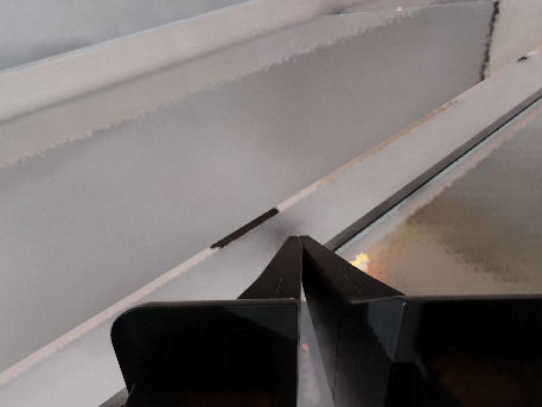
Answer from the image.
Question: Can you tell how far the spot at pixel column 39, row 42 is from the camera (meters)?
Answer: Approx. 0.328 m.

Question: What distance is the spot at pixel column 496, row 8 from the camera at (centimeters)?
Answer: Approx. 26.9 cm.

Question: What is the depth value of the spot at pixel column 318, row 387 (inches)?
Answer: Approx. 4.0 in.

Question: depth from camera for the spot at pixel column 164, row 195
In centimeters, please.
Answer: Approx. 11.8 cm.

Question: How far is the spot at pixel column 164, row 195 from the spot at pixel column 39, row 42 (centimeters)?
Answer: Approx. 39.2 cm.

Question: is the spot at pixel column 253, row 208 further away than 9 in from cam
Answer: No.

